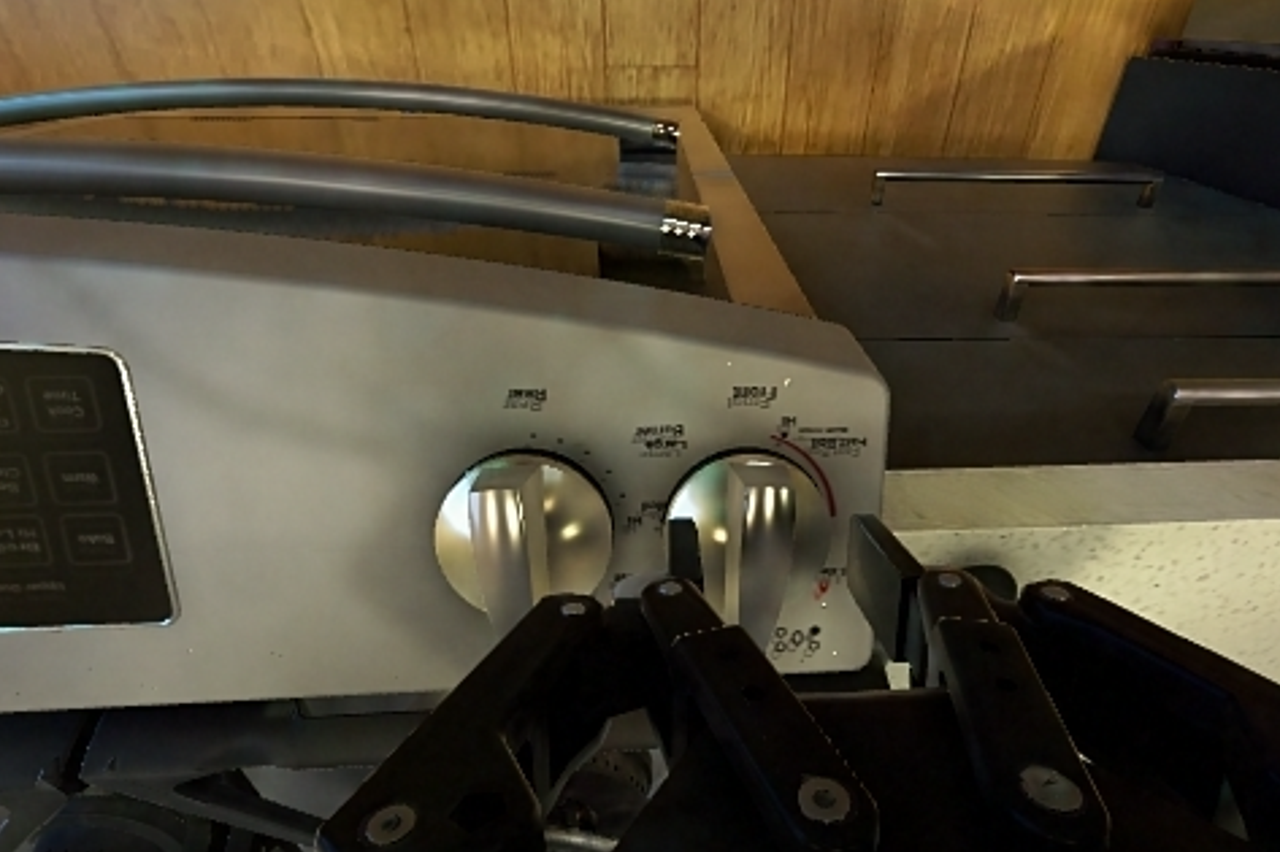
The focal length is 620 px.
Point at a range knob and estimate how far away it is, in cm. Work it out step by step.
Location: (564, 526)
Opposite edges: (444, 573), (603, 491)
Size in pixels = sqrt((603 - 444)^2 + (573 - 491)^2) = 179 px
Actual size: about 5.3 cm
Distance from the camera = focal length * actual size / size in pixels = 620 * 5.3 / 179 = 18.4 cm
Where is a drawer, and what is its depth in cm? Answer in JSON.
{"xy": [1256, 261], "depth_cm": 57.3}
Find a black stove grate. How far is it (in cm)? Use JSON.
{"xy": [23, 761], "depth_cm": 20.5}
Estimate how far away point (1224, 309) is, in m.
0.47
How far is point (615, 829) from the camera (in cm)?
32.2
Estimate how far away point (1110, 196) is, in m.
0.77
